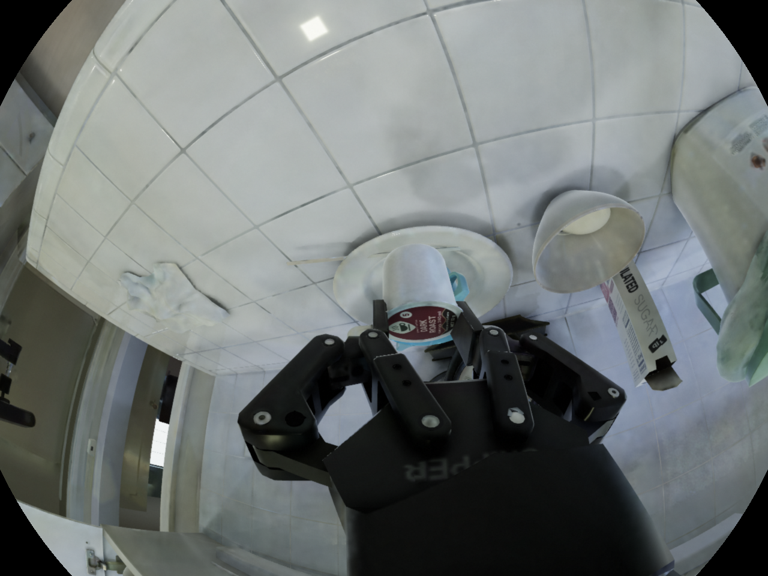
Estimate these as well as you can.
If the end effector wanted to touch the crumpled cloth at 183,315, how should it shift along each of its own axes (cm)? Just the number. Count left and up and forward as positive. +36, -12, +24
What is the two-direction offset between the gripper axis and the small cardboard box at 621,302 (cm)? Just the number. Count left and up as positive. -27, -4
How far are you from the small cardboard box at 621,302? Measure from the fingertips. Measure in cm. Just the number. 28
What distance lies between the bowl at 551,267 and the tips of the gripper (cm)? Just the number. 20
